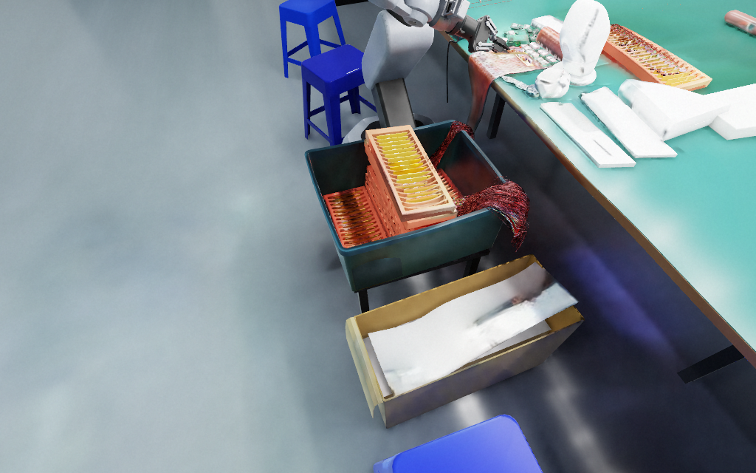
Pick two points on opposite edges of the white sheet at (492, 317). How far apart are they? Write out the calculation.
Physical span ≈ 60.5 cm
Opposite edges: (380, 365), (564, 287)
Span in the image = √((564 - 380)² + (365 - 287)²) = 200 px
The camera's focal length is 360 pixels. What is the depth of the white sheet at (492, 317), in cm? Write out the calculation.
Depth = focal length × physical span / span in the image = 360 × 60.5 / 200 = 108.9 cm
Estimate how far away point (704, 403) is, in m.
1.236
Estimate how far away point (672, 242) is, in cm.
71.7
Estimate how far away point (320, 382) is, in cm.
132.2
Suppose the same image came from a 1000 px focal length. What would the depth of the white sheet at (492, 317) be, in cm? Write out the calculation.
Depth = focal length × physical span / span in the image = 1000 × 60.5 / 200 = 302.5 cm
